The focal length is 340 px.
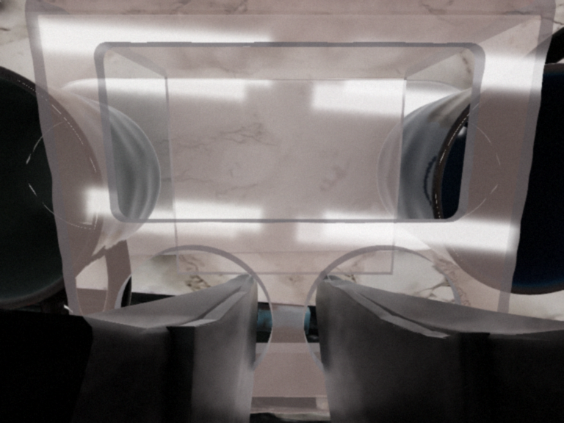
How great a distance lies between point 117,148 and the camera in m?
0.147

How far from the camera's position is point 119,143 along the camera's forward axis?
151 millimetres

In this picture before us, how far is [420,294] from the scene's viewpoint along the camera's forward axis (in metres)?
0.238

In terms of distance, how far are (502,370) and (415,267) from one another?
0.750ft

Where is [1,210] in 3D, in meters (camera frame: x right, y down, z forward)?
(-0.148, -0.001, 0.181)

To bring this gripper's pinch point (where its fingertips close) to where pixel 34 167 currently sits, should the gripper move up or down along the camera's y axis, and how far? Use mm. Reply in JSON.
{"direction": "up", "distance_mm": 39}

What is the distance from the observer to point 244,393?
0.223ft

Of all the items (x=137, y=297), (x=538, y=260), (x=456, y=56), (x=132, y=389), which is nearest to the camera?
(x=132, y=389)

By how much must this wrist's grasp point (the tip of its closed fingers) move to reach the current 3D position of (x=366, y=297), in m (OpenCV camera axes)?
(0.011, 0.000, -0.039)

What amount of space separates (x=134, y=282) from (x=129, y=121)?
106mm

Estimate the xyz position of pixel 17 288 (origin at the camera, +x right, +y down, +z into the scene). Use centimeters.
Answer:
(-10.9, 3.2, 14.1)

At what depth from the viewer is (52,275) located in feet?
0.494

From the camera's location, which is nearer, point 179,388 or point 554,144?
point 179,388

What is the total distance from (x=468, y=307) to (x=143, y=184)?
0.161 metres

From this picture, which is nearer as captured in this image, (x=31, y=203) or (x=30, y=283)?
(x=30, y=283)

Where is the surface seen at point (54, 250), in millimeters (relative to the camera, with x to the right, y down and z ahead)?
(-122, 21, 183)

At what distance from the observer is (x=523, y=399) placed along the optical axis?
0.020 meters

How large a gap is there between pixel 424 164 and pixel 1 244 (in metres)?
0.201

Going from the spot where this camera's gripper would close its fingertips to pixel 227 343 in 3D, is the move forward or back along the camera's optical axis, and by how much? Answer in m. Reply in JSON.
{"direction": "back", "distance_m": 0.051}

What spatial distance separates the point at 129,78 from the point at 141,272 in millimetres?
123

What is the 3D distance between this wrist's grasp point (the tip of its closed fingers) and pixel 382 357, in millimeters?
54

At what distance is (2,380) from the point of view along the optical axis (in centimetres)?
2.5

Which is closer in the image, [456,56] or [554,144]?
[554,144]

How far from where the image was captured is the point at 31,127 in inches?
7.56

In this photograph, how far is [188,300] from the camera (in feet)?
0.151

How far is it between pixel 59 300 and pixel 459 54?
9.86 inches

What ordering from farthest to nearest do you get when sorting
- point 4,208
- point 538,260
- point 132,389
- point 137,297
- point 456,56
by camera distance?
point 137,297 > point 456,56 > point 4,208 > point 538,260 > point 132,389
